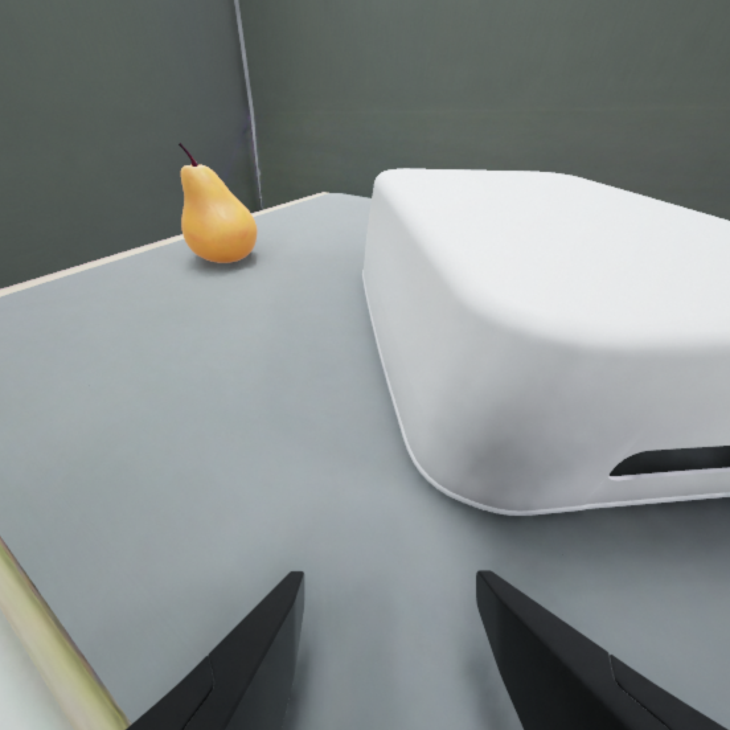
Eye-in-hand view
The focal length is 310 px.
**Question:** Does the orange pear at (208,206) or the white container at (594,284) sit farther from the camera?
(a) the white container (b) the orange pear
**Answer:** b

**Question:** Does pixel (64,17) or pixel (284,312) sit farther from the camera?
(a) pixel (284,312) (b) pixel (64,17)
**Answer:** b

**Question:** Does pixel (434,286) or pixel (306,270) sit farther from the camera?
(a) pixel (306,270) (b) pixel (434,286)
**Answer:** a

**Question:** Does pixel (99,470) or pixel (113,282) sit farther from the camera?
(a) pixel (99,470) (b) pixel (113,282)
**Answer:** b

